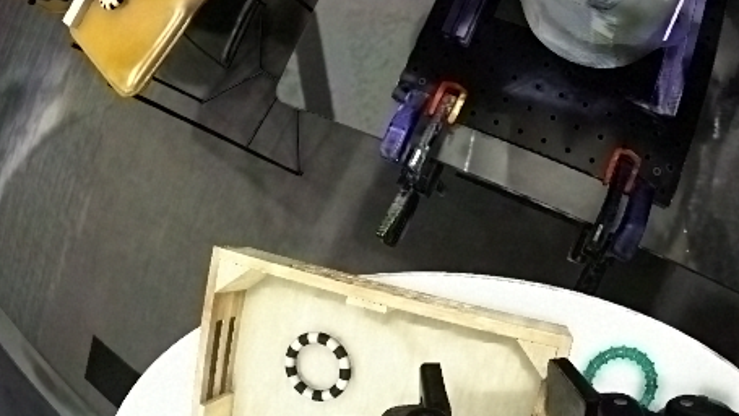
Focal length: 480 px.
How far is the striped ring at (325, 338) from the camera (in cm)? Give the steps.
Physical span ≈ 5.9 cm
Opposite edges: (293, 341), (343, 391)
Span in the image = √((343 - 293)² + (391 - 341)²) = 71 px
Distance = focal length × physical span / span in the image = 480 × 5.9 / 71 = 39.9 cm
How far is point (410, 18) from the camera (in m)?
0.512
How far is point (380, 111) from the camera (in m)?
0.514
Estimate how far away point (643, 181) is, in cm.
40.7
